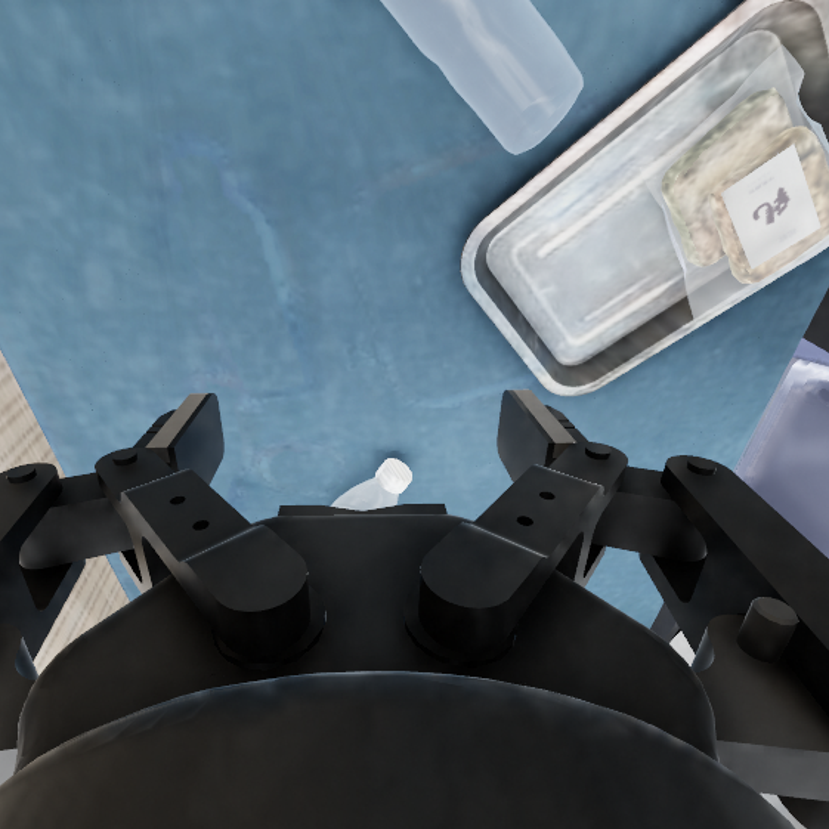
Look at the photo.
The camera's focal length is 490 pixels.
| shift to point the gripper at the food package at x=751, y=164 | Right: 24.7 centimetres and up: 7.9 centimetres. |
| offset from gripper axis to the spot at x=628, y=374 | Right: 24.8 centimetres and down: 8.7 centimetres. |
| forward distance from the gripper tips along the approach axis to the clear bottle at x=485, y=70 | 19.0 centimetres. |
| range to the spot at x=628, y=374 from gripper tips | 38.4 centimetres. |
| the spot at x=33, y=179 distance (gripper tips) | 34.8 centimetres. |
